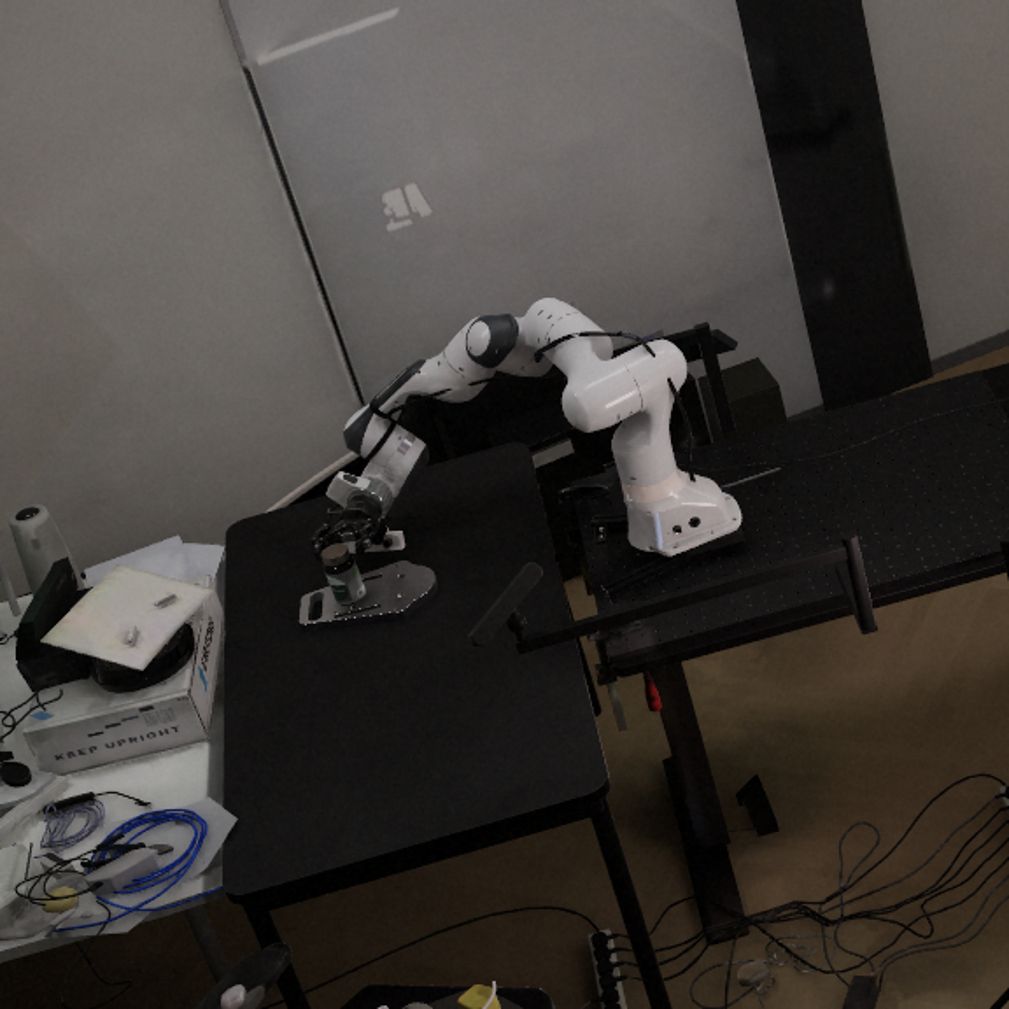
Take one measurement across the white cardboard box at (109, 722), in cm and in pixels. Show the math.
Real size: about 40.5 cm
Opposite edges: (36, 764), (218, 661)
Size in the image = sqrt((218 - 36)^2 + (764 - 661)^2) = 209 px
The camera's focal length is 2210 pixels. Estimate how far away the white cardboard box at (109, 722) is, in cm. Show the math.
Distance from the camera = focal length * real size / size in the image = 2210 * 40.5 / 209 = 428.3 cm
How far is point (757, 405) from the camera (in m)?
5.736
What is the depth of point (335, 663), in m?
4.332
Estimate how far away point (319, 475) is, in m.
5.432
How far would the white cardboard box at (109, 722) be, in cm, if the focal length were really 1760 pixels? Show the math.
Distance from the camera = focal length * real size / size in the image = 1760 * 40.5 / 209 = 341.1 cm
